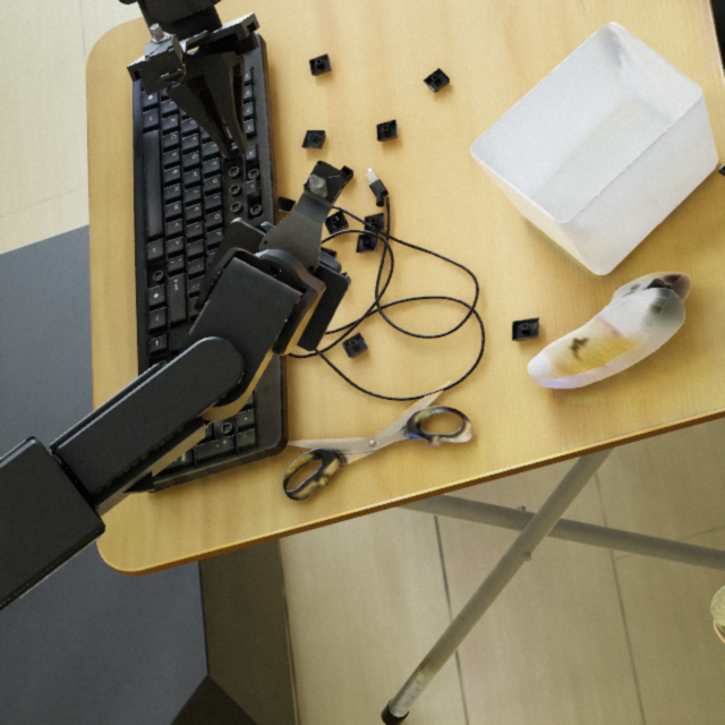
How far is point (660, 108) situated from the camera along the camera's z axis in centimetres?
237.8

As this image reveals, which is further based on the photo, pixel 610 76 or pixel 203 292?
pixel 610 76

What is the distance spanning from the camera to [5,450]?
2.824 meters

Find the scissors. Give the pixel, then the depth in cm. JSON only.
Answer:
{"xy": [329, 466], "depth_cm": 232.7}

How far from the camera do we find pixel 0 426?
2.842 metres

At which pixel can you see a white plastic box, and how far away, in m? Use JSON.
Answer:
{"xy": [612, 170], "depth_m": 2.379}

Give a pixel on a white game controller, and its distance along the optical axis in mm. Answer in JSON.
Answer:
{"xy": [608, 334], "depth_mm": 2251}

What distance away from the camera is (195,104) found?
7.752 feet

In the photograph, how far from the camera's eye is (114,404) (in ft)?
6.904

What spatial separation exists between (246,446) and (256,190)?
24.9cm

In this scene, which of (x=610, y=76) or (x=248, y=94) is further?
(x=248, y=94)

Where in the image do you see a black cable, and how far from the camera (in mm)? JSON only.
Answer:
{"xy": [376, 300], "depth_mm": 2395}

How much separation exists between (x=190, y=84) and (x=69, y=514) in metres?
0.450

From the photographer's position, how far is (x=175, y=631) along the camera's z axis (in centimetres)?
264.0

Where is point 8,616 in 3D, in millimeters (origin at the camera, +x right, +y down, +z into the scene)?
(-328, 236, 2720)

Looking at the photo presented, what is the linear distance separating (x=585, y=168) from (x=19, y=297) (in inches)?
29.46

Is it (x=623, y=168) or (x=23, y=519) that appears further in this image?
(x=623, y=168)

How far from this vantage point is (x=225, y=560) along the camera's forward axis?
8.994 ft

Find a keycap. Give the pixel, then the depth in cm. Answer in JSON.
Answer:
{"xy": [529, 329], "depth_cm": 232.7}

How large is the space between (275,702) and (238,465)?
0.459 metres

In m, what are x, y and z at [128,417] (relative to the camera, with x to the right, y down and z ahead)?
(-0.168, 0.039, 2.102)

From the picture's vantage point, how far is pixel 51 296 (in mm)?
2903
